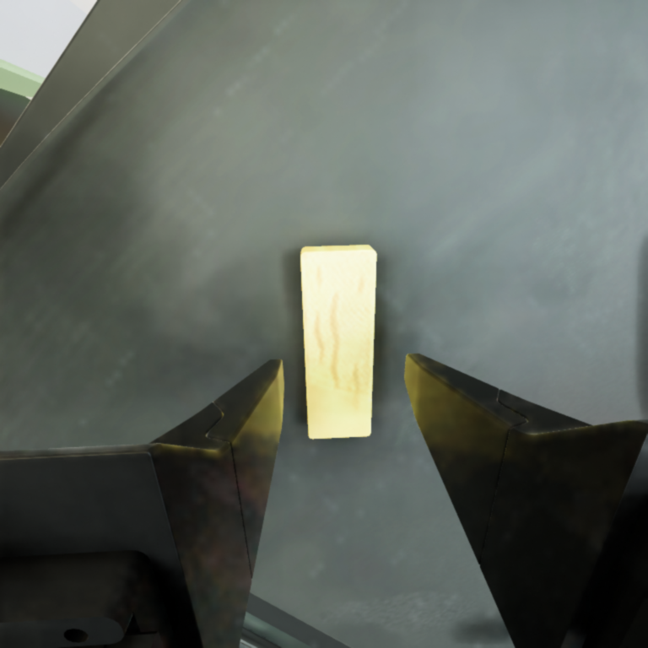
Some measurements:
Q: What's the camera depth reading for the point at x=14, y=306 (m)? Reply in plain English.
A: 0.124 m from the camera.
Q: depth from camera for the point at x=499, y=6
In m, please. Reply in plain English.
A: The depth is 0.097 m.
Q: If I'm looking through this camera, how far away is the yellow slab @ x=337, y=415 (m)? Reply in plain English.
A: About 0.135 m from the camera.
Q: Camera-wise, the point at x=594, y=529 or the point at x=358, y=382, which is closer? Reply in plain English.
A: The point at x=594, y=529 is nearer.
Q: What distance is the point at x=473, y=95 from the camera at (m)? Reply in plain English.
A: Close to 0.105 m.
